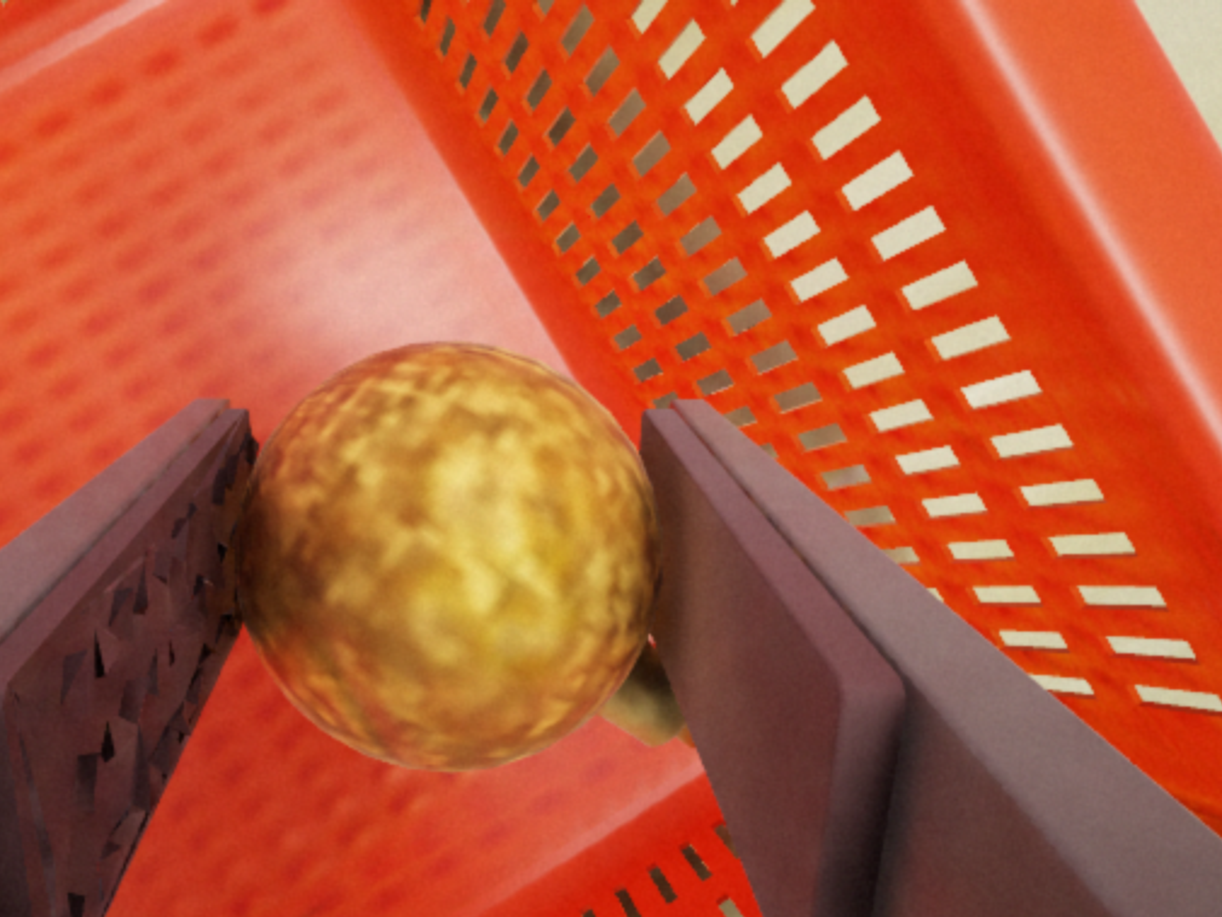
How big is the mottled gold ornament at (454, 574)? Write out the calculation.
Real span ≈ 3.5 cm
Opposite edges: (429, 341), (475, 769)
Apparent span = √((475 - 429)² + (769 - 341)²) = 430 px
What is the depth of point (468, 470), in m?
0.072
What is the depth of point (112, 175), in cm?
18.7
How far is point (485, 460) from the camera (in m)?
0.073
